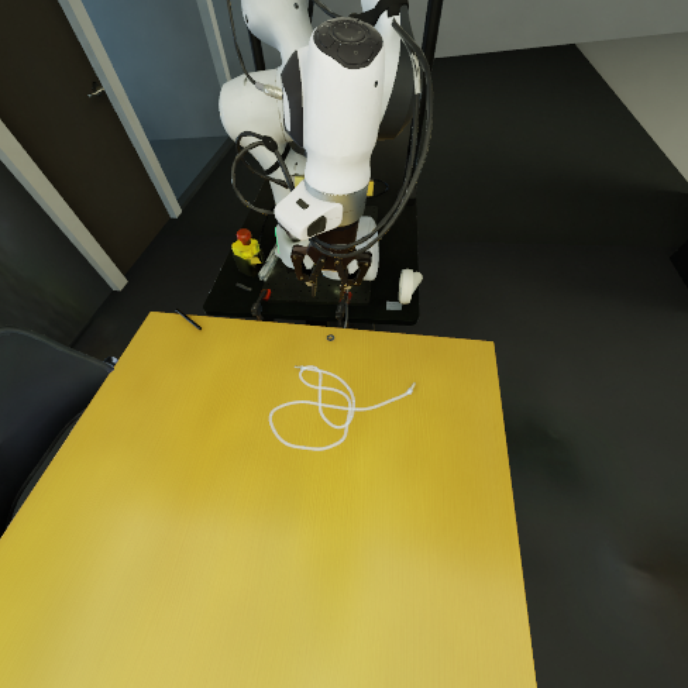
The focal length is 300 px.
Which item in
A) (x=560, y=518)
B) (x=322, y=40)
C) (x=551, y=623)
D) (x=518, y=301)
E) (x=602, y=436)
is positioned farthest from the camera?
(x=518, y=301)

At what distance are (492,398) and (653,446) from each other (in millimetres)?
1523

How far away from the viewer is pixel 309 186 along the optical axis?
413 millimetres

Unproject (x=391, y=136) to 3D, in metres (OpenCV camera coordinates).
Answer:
(0.056, -0.284, 0.465)

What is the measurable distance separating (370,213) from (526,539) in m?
1.470

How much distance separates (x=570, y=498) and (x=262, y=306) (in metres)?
1.587

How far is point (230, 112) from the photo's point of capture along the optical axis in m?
0.595

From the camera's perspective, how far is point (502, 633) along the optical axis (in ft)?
1.347

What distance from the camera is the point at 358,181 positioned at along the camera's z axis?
40.5 cm

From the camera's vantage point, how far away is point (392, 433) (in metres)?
0.594

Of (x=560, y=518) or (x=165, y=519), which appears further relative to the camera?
(x=560, y=518)

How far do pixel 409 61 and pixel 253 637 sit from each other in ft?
2.643

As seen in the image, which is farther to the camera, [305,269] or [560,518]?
[560,518]

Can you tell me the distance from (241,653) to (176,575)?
0.157 meters

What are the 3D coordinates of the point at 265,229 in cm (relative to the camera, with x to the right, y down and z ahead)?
(-29.1, -38.5, 105.3)

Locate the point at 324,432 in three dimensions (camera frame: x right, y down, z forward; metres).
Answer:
(-0.049, 0.187, 0.594)

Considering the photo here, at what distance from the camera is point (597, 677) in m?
1.050

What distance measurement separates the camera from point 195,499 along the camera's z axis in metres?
0.505

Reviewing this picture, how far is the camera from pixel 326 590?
43.0 centimetres

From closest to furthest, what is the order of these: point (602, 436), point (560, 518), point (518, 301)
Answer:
point (560, 518)
point (602, 436)
point (518, 301)

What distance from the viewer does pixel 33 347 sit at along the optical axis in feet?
1.902

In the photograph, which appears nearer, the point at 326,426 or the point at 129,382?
the point at 326,426

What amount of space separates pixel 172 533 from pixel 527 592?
141.7cm
